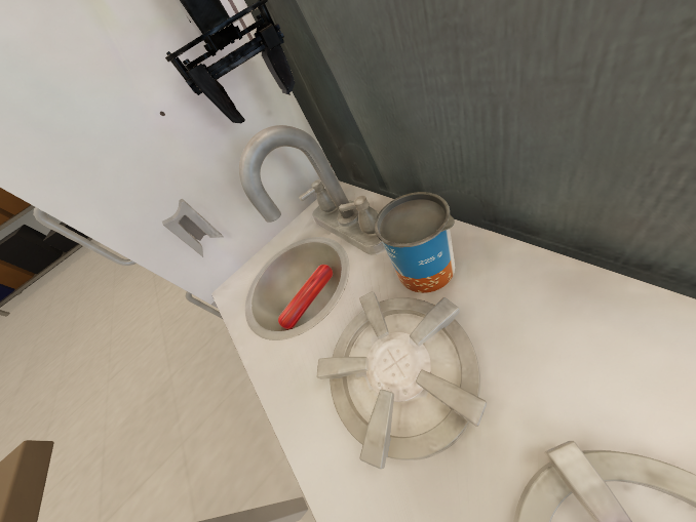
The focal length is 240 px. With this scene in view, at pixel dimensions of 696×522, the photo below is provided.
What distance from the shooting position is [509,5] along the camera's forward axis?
15.8cm

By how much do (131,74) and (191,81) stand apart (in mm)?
91

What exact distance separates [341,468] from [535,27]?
34.5 cm

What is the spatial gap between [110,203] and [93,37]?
0.506 feet

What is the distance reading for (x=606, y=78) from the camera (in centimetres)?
14.9

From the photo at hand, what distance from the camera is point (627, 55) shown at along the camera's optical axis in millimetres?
136

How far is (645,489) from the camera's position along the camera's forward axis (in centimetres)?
12.1

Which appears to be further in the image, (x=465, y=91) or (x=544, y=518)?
(x=465, y=91)

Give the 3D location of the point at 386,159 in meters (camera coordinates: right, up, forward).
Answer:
(0.067, 0.165, 0.392)

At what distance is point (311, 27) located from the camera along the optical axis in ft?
0.972

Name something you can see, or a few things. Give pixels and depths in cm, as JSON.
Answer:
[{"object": "metal can", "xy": [401, 219], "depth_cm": 21.8}, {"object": "red toy sausage", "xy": [312, 286], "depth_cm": 33.9}, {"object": "freezer door", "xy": [89, 245], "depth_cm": 32.9}, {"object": "spout", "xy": [253, 185], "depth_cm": 24.4}, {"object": "tap handle", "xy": [362, 205], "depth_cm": 28.0}]

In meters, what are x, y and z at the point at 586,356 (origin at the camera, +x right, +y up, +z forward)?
(0.173, -0.069, 0.163)

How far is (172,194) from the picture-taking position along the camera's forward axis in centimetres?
31.9

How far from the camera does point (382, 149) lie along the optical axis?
379mm

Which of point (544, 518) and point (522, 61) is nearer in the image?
point (544, 518)

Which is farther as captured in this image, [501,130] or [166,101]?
[166,101]

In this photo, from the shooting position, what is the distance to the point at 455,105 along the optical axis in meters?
0.237

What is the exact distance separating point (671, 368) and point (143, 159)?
1.636 feet
